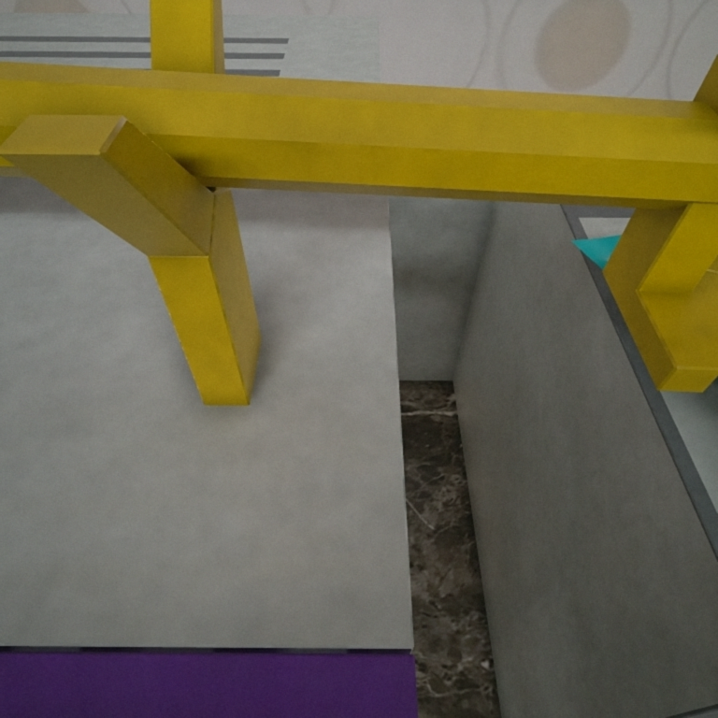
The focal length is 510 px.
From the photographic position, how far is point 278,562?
0.07 m

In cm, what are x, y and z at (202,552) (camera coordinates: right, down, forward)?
(-2.2, 2.7, 7.2)

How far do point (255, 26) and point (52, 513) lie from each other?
0.21 m

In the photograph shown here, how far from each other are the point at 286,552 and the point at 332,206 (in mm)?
86

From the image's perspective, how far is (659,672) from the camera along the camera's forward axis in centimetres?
12.7

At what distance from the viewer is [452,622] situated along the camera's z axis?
295 mm

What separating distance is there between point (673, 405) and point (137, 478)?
0.416 feet

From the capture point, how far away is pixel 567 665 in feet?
0.60

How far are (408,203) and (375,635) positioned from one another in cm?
25.5

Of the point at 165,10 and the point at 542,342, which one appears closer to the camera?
the point at 165,10

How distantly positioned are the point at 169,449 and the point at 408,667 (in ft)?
0.16

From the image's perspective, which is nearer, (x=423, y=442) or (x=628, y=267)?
(x=628, y=267)

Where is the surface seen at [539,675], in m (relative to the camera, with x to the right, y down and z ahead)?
(0.074, 0.130, 0.211)

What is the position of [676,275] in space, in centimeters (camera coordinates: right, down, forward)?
(4.3, -1.1, 7.0)

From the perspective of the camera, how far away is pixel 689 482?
0.387ft

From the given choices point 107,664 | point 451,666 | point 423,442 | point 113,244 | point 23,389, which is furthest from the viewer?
point 423,442

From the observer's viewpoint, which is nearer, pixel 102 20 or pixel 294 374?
pixel 294 374

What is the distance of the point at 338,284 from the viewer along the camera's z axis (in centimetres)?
10.9

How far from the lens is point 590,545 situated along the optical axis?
166mm

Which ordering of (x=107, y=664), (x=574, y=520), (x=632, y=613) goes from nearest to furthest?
(x=107, y=664), (x=632, y=613), (x=574, y=520)

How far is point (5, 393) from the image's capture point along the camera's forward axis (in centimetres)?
9.0

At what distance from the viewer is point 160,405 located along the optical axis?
89 millimetres

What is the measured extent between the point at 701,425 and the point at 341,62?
167mm
